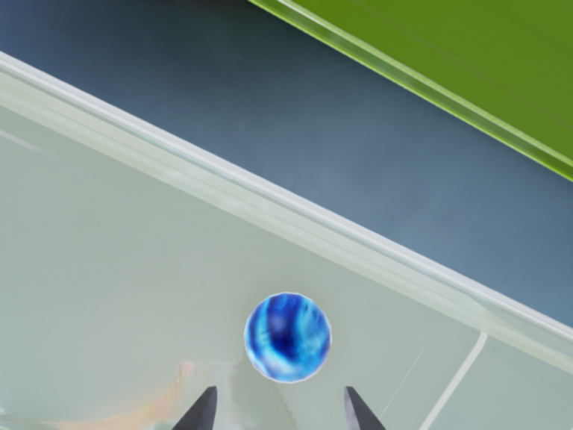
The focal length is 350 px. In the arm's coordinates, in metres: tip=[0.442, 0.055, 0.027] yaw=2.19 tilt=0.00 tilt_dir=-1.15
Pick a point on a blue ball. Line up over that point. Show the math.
Blue ball: at (274, 338)
Going straight down, the gripper lands at: (280, 368)
Error right in the image ≈ -0.002 m
Error up in the image ≈ 0.009 m
Image right, in the arm's axes = (cos(yaw), sin(yaw)) = (cos(2.19), sin(2.19)) = (-0.580, 0.814)
Image up, in the arm's axes = (-sin(yaw), cos(yaw)) = (-0.814, -0.580)
Move = error right × image right + error up × image up = -0.002 × (-0.580, 0.814) + 0.009 × (-0.814, -0.580) = (-0.006, -0.007) m
New position = tip + move = (0.442, 0.055) + (-0.006, -0.007) = (0.436, 0.048) m
Distance to move = √((-0.006)² + (-0.007)²) = 0.009 m
Lined up before the move (within 0.02 m)? 0.009 < 0.02, so yes
